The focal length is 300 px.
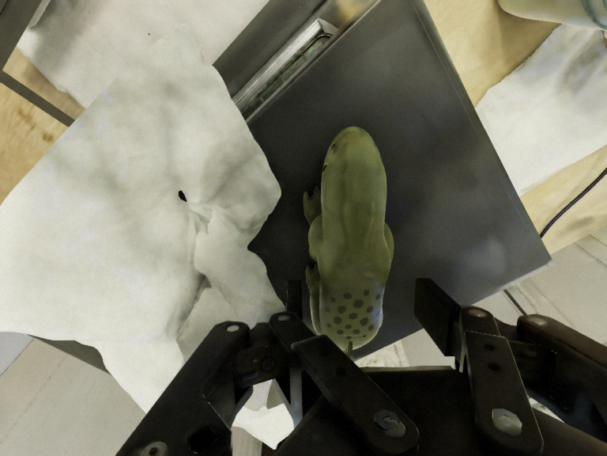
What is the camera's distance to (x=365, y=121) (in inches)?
6.22

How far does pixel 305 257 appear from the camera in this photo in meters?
0.205

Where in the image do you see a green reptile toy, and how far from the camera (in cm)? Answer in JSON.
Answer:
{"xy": [359, 273], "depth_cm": 13.9}

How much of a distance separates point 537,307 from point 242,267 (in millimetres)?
1470

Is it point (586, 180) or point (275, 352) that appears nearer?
point (275, 352)

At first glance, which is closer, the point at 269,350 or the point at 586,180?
the point at 269,350

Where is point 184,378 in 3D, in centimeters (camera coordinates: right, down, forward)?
(-3.3, 4.2, 8.4)

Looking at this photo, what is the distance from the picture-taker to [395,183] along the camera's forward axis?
0.177 m

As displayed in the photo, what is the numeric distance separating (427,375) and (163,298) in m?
0.134

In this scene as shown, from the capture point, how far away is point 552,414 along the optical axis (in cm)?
96.9

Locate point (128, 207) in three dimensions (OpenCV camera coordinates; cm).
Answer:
(-9.3, -1.1, 15.9)

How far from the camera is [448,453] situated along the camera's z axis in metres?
0.063

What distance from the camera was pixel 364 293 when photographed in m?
0.145

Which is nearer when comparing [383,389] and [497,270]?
[383,389]

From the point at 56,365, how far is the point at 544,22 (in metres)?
1.668

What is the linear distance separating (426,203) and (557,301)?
1.406 m

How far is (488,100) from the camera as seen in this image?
343mm

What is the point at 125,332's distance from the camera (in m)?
0.163
